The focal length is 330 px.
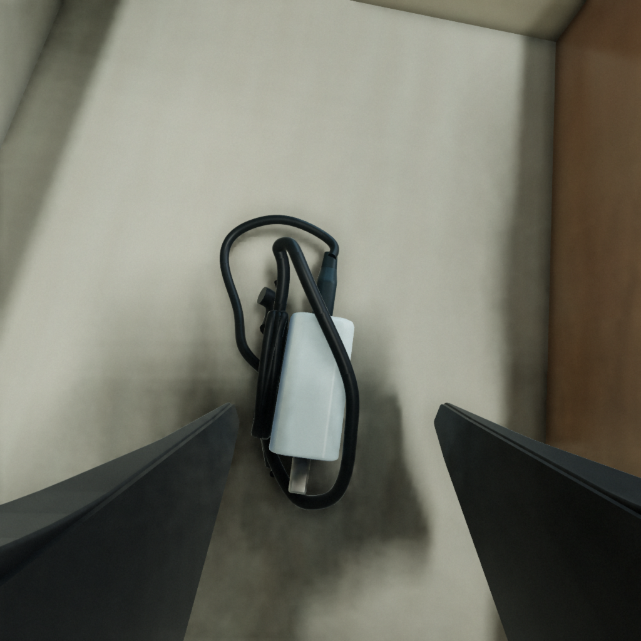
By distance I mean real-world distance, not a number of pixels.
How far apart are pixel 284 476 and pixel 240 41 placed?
218mm

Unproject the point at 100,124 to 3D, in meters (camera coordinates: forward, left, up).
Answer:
(0.164, 0.109, 0.097)

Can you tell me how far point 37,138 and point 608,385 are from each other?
269mm

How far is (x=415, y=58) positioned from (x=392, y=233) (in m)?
0.11

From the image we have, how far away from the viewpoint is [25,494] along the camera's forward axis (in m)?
0.13

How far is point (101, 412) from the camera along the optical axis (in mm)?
138

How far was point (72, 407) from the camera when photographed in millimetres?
137

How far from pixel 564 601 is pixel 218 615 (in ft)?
0.41

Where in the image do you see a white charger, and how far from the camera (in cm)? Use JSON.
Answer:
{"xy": [302, 417], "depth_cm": 10.6}

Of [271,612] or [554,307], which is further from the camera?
[554,307]

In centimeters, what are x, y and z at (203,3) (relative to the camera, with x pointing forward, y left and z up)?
(18.2, 6.4, 17.4)

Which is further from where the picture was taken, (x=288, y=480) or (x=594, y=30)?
(x=594, y=30)

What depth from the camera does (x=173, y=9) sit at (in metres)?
0.18

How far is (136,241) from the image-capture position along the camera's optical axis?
15.3 cm

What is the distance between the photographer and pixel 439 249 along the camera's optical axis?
16.2cm

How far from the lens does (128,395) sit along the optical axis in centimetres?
14.0

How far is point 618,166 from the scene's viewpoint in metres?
0.13

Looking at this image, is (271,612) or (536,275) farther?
(536,275)
